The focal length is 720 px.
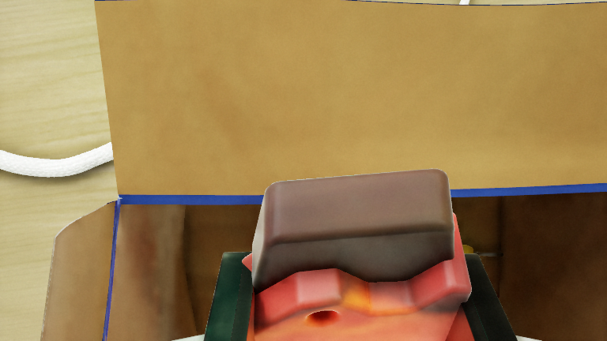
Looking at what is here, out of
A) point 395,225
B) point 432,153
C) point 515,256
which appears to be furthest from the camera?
point 515,256

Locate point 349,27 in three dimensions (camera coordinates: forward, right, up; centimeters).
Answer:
(25.4, 1.6, 5.0)

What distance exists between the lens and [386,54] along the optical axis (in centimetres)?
26.1

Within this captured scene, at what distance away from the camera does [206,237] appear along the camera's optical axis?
532 millimetres

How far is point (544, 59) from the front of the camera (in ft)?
0.854

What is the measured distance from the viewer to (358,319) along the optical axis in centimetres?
13.0

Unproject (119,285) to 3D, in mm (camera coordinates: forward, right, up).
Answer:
(318, -81, -51)

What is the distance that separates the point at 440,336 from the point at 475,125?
0.155m

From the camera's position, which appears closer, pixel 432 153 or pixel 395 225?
pixel 395 225

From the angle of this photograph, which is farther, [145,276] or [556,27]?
[145,276]

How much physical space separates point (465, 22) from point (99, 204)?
35.7 cm

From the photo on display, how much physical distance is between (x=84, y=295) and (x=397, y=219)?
190 mm

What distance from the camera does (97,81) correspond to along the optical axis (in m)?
0.528

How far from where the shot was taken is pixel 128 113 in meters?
0.267

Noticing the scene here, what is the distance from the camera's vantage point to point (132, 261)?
336mm

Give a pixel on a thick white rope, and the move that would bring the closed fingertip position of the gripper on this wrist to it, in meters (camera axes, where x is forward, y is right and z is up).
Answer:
(10,166), offset (0.366, -0.220, 0.028)

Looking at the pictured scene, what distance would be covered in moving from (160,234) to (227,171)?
5.02 inches

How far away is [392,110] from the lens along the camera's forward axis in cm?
27.6
